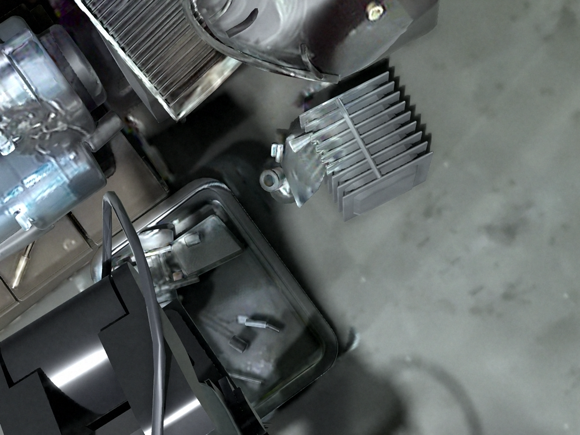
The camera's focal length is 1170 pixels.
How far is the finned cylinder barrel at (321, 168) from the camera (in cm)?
133.6
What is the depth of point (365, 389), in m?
1.315
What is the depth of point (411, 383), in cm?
131.3
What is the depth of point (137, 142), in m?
1.388
